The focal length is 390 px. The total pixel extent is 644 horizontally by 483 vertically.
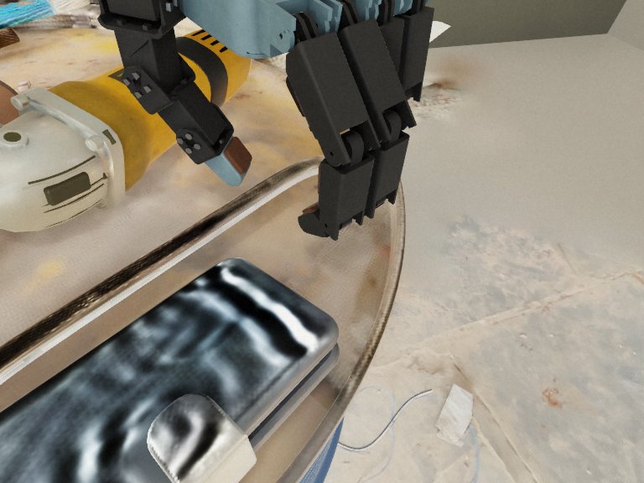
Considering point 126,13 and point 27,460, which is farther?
point 126,13

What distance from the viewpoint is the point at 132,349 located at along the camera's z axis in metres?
0.18

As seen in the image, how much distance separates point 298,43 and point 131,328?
6.06 inches

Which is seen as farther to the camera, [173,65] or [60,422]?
[173,65]

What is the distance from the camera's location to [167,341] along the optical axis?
7.27 inches

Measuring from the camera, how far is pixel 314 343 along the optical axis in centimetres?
18.0

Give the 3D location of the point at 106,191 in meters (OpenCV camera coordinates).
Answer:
(-0.148, -0.034, 0.265)

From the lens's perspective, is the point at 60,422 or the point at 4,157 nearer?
the point at 60,422

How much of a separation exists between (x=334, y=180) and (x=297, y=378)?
9.0 cm

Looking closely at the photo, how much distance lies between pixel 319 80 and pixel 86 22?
48.7cm

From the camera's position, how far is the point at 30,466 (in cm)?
14.5

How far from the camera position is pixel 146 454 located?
0.15 m

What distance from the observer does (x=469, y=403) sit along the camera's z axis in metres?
1.10

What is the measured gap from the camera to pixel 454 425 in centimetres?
105.8

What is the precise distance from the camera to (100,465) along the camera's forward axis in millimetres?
144

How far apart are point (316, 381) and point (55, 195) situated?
0.18 meters

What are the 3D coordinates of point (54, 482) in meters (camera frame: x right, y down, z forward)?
(-0.098, 0.088, 0.141)
